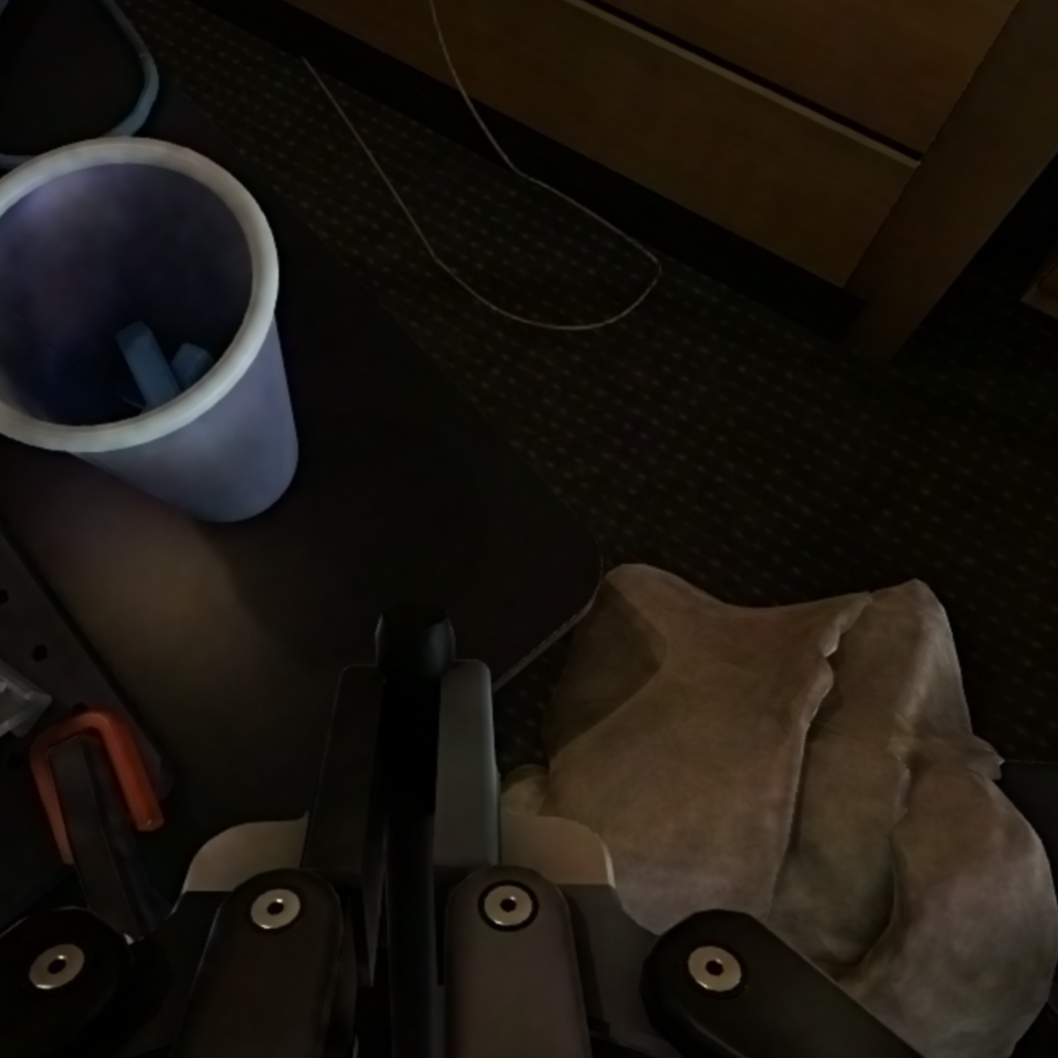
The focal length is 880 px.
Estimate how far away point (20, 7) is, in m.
0.383
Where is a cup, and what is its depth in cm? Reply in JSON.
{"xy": [8, 357], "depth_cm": 24.1}
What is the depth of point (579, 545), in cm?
30.9
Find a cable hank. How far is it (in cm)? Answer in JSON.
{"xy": [148, 99], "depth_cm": 36.1}
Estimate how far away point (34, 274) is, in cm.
24.7
